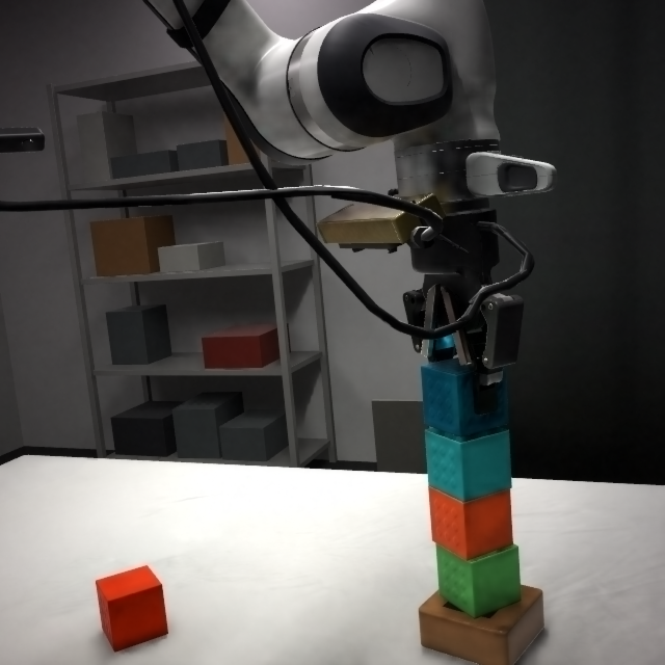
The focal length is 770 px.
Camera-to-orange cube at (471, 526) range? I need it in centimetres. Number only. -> 66.5
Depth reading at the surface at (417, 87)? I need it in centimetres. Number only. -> 56.0
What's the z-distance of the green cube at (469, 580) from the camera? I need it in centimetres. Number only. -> 67.3
